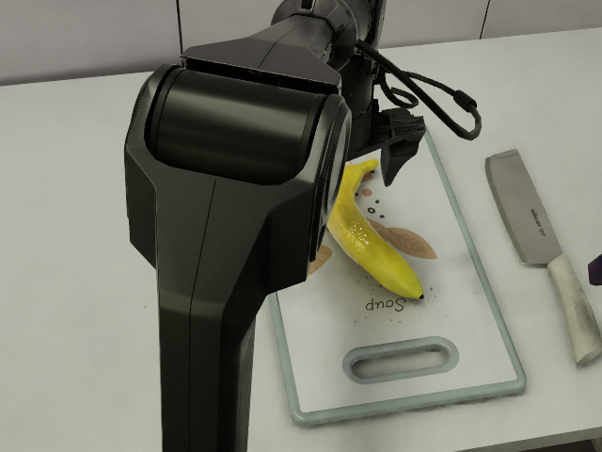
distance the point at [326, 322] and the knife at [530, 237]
9.9 inches
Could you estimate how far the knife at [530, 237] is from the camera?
36.3 inches
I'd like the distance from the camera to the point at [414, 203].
37.0 inches
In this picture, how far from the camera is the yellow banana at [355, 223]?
34.2 inches
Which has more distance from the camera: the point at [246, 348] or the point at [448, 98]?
the point at [448, 98]
